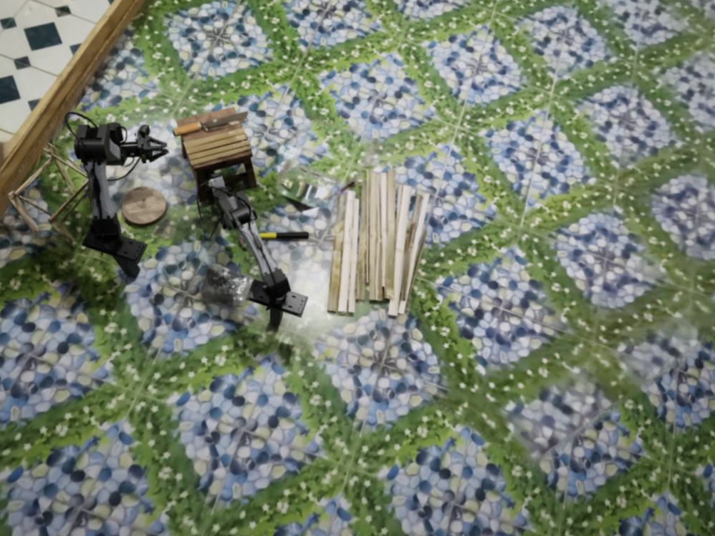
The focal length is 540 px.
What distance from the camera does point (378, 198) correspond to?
2.500 meters

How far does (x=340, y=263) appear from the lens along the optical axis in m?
2.361

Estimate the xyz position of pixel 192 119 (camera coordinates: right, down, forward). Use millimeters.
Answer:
(-684, -615, 2226)

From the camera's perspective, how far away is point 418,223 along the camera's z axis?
250.9 cm

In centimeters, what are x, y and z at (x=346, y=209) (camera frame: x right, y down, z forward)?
(-5.2, -26.9, 246.2)

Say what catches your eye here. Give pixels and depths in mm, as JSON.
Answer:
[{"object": "wooden slat panel", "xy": [200, 142], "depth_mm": 2181}, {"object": "brown stool", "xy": [244, 156], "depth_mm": 2209}, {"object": "long wooden strip", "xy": [347, 236], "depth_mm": 2406}]

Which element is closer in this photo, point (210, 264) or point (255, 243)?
point (255, 243)

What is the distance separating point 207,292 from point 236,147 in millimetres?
608

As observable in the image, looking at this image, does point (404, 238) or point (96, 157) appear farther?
point (404, 238)

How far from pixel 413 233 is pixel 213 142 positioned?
0.959 metres

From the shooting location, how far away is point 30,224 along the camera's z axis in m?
2.173

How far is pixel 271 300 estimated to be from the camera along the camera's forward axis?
6.211 ft

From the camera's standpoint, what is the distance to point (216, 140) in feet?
7.209

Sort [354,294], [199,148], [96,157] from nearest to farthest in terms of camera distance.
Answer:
[96,157]
[199,148]
[354,294]

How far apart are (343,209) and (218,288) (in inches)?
25.96

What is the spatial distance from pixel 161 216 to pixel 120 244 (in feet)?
1.352

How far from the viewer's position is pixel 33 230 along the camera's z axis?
220.3 cm

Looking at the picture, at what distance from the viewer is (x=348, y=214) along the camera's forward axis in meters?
2.446
